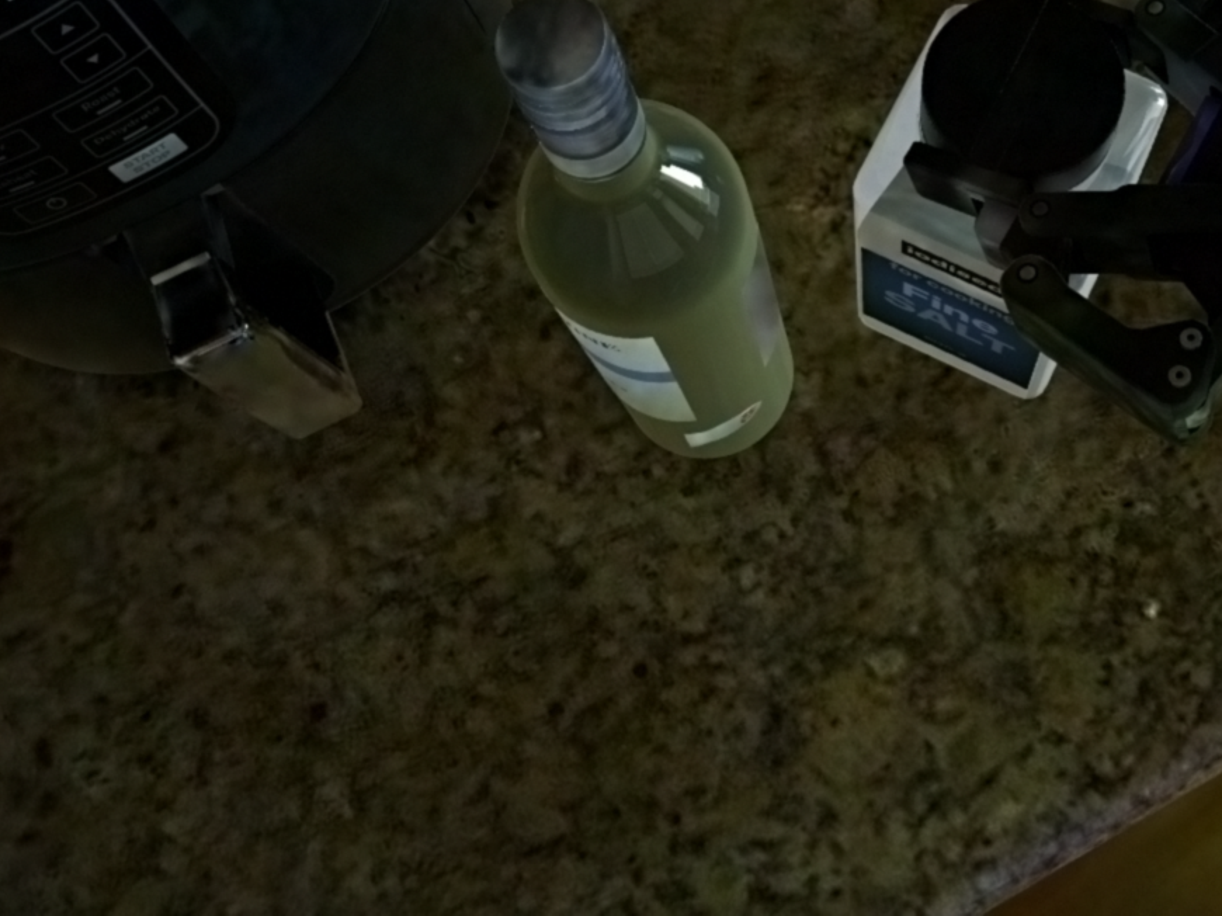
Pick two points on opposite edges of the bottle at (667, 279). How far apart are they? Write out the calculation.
True size: about 7.0 cm
Edge pixels: (561, 317), (764, 245)
Size in the image = sqrt((764 - 561)^2 + (317 - 245)^2) = 215 px
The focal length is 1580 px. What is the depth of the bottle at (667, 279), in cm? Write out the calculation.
Distance = focal length * true size / size in the image = 1580 * 7.0 / 215 = 51.4 cm
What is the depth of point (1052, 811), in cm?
60.9
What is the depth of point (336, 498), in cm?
67.3
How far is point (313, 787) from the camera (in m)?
0.632
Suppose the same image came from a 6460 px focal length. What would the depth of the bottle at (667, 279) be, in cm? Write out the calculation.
Distance = focal length * true size / size in the image = 6460 * 7.0 / 215 = 210.3 cm
